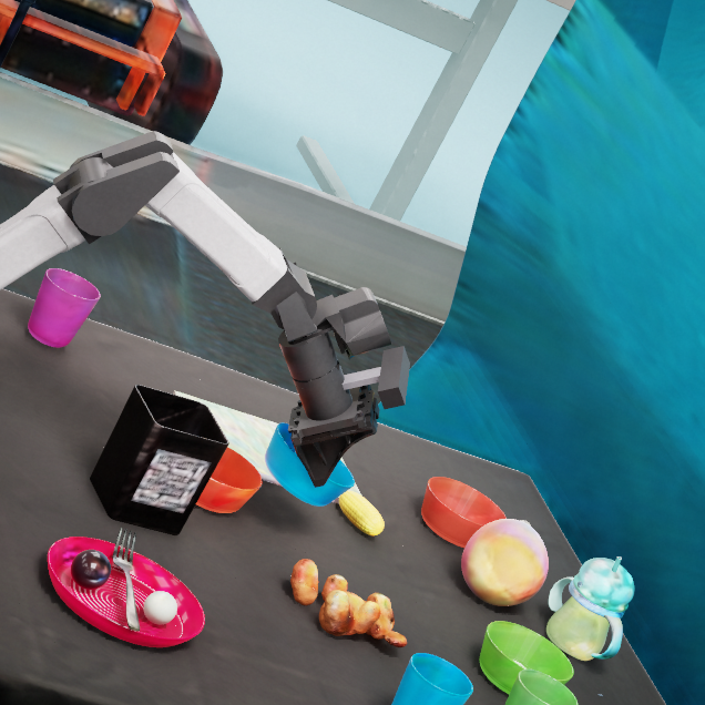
What's the depth of the sippy cup near (579, 632) in this frame, in m?
=> Approx. 3.44 metres
how far is the black bin near (171, 436) from the sippy cup near (579, 632) in real life
Answer in m.
=> Approx. 0.62 metres
I want to know how far the black bin near (171, 436) is from the camera. Answer in m.
=> Approx. 3.15 metres
which is deeper pixel (576, 486) or pixel (367, 382)
=> Pixel (576, 486)
